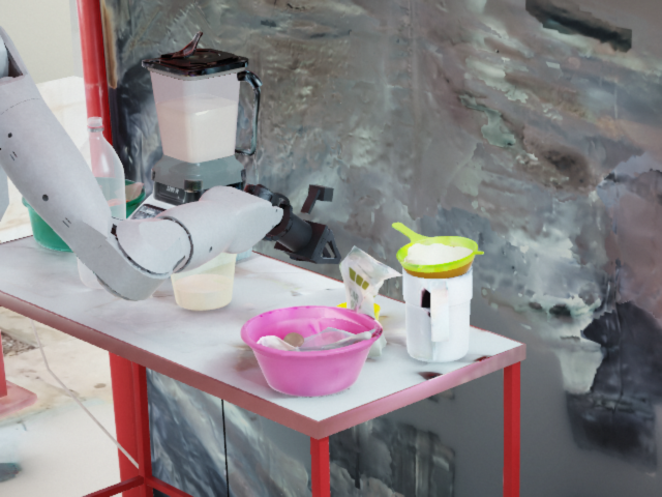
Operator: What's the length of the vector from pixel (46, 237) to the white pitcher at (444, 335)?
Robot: 1.08 meters
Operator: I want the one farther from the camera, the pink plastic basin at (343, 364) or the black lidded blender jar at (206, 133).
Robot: the black lidded blender jar
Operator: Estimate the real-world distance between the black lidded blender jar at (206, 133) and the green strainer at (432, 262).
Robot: 0.64 meters
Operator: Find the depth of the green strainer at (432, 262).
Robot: 3.45 meters
